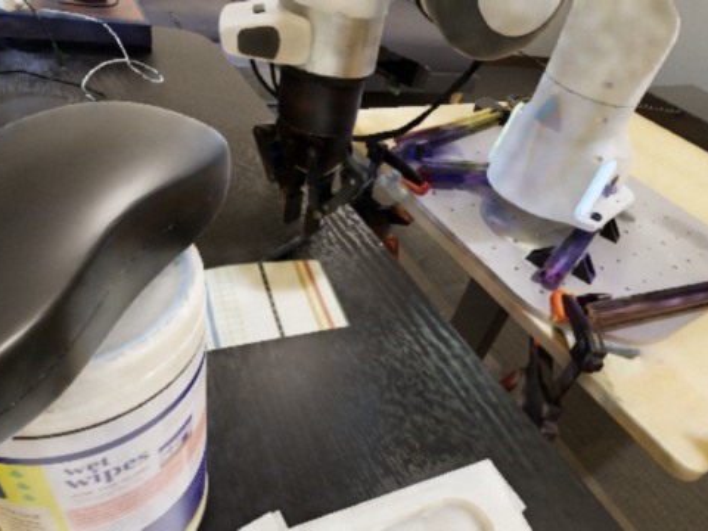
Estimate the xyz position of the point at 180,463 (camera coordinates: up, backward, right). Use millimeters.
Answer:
(-98, -242, -85)

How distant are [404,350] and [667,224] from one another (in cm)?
51.7

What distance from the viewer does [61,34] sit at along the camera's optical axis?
2.652 ft

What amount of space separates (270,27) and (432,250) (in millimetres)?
1533

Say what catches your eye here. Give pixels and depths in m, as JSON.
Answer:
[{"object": "striped printed card", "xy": [241, 303], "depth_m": 0.469}, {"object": "black glasses case", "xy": [9, 297], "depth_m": 0.127}]

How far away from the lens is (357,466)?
1.226 ft

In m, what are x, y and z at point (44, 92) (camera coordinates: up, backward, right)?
(0.247, -0.709, -0.438)

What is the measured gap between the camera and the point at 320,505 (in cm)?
34.7

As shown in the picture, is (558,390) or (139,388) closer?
(139,388)

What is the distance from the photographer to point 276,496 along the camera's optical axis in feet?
1.137

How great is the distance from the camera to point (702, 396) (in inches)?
18.42

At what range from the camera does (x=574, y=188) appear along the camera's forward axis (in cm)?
54.6

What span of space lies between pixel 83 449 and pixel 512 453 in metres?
0.339

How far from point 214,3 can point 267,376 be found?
2136mm

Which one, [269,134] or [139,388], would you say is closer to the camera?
[139,388]

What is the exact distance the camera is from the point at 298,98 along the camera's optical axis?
41.0cm

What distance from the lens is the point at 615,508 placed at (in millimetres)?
1175

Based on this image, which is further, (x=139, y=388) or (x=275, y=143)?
(x=275, y=143)
